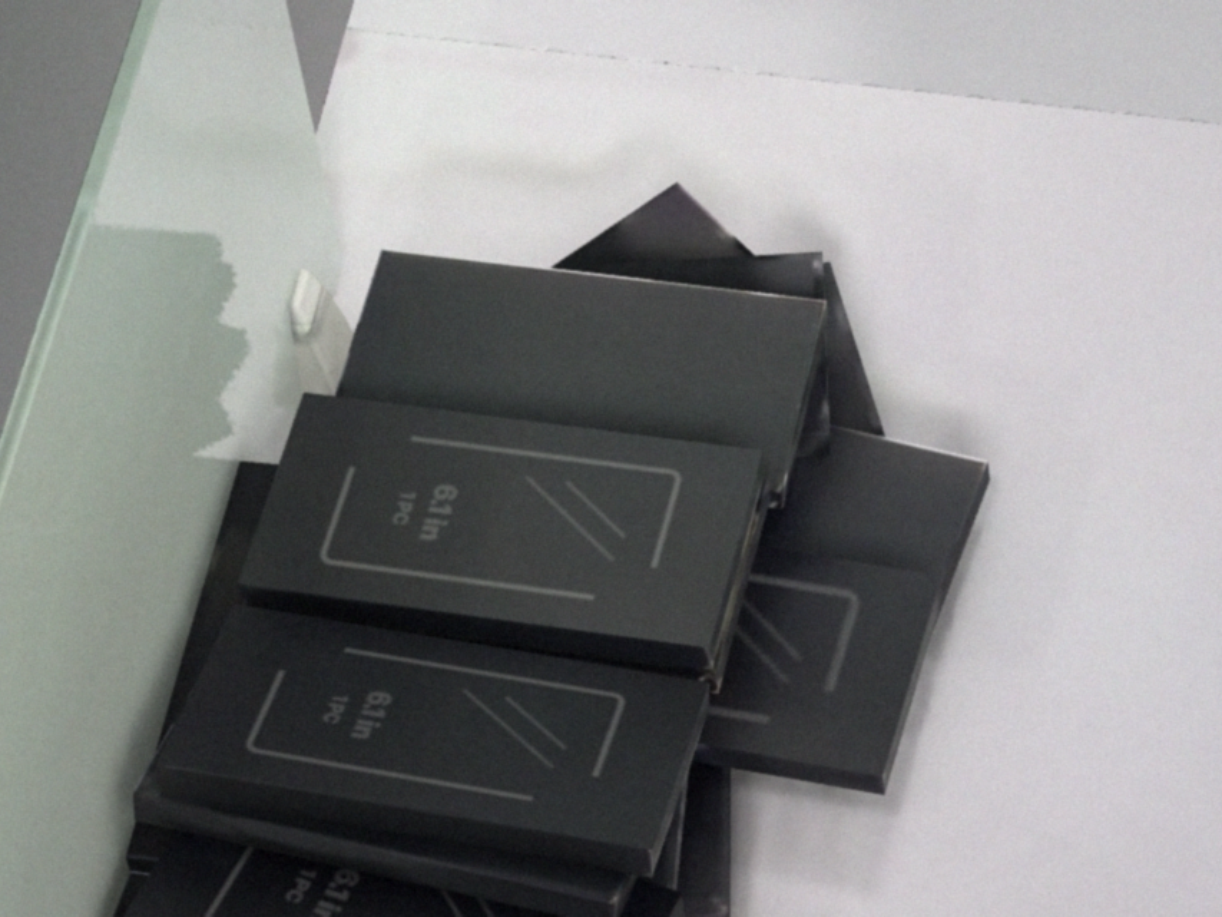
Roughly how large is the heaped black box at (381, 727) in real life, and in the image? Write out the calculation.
Real size ≈ 18.6 cm
Edge pixels: (190, 694), (684, 780)
Size in pixels = sqrt((684 - 190)^2 + (780 - 694)^2) = 501 px
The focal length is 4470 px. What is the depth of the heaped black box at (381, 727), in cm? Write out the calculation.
Distance from the camera = focal length * real size / size in pixels = 4470 * 18.6 / 501 = 166.0 cm
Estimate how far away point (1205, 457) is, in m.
1.80
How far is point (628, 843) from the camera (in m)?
1.58
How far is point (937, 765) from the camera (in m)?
1.73
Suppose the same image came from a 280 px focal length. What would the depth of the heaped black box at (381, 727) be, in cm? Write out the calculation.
Distance from the camera = focal length * real size / size in pixels = 280 * 18.6 / 501 = 10.4 cm
